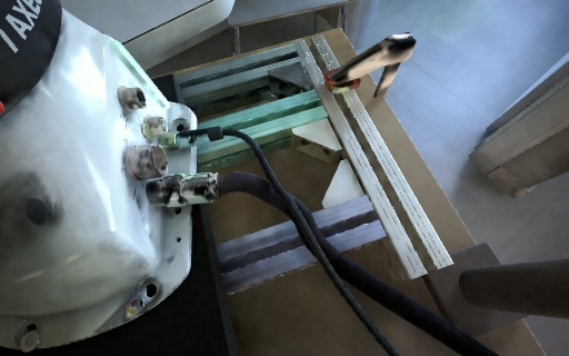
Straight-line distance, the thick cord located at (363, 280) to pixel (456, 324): 9.9 cm.
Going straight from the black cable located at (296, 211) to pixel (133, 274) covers 11.3 cm.
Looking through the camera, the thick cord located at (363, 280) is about 17.0 cm away.
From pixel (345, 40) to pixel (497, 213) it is 101.4 cm.
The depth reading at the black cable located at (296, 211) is 17.0 cm.
